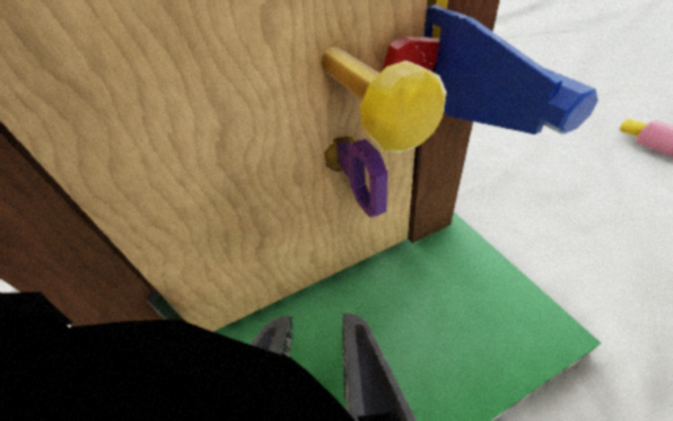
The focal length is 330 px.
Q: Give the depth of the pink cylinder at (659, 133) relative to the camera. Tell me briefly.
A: Maybe 29 cm.
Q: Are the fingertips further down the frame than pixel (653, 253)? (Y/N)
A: Y.
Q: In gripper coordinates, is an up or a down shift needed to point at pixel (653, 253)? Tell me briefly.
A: The gripper should go down.
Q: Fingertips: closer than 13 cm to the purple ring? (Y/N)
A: Y.
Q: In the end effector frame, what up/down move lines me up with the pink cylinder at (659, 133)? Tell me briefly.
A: Nudge it 6 cm up.
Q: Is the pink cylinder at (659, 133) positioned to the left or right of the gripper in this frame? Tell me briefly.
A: Right, as far as I can tell.
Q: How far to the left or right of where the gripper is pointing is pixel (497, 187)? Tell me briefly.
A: Something like 15 cm to the right.
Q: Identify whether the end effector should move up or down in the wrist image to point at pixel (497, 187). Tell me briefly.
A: Up from the camera's view.
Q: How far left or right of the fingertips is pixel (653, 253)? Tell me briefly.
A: From here, 22 cm to the right.
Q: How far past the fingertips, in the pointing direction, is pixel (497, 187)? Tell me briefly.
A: 18 cm forward.
